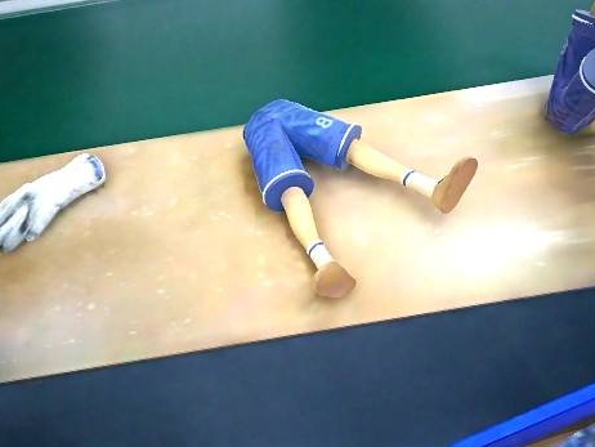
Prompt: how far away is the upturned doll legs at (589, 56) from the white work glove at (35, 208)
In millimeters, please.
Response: ~703 millimetres.

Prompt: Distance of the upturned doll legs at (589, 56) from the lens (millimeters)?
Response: ~606 millimetres.

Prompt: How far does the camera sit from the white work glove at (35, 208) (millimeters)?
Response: ~696 millimetres.

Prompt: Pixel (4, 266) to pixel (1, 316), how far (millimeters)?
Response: ~73 millimetres.

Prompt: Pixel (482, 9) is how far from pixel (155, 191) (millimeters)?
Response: ~616 millimetres.

